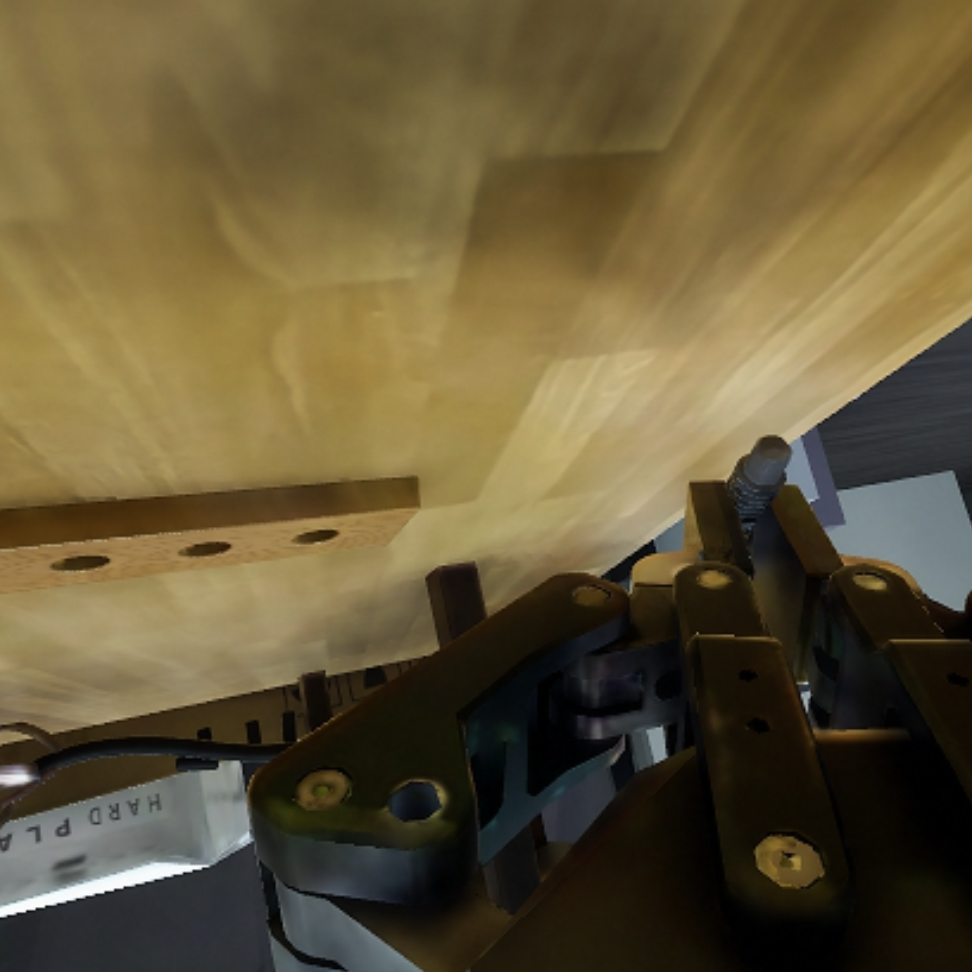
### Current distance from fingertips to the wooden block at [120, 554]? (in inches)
6.3

